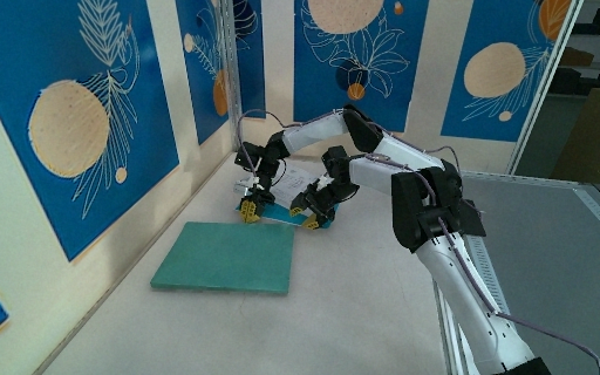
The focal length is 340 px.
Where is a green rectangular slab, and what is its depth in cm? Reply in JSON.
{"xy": [240, 271], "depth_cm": 78.6}
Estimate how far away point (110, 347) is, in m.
0.640
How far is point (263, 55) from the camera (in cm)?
119.2
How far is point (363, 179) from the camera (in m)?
0.704
